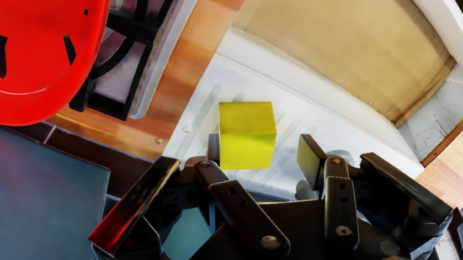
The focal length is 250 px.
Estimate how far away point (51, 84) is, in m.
0.128
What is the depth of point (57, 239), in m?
0.104
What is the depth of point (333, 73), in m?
0.285
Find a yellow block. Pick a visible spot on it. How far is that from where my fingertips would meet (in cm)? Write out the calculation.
Where the fingertips would meet: at (258, 144), depth ≈ 17.0 cm
Yellow block: at (248, 123), depth ≈ 17.8 cm
Ahead = object depth - fingertip depth = 17.8 - 17.0 = 0.8 cm
Right of the fingertips ≈ -0.7 cm
Down from the fingertips ≈ -1.4 cm
Straight-line distance = sqrt(ahead^2 + right^2 + down^2) = sqrt(0.8^2 + (-0.7)^2 + (-1.4)^2) = 1.8 cm
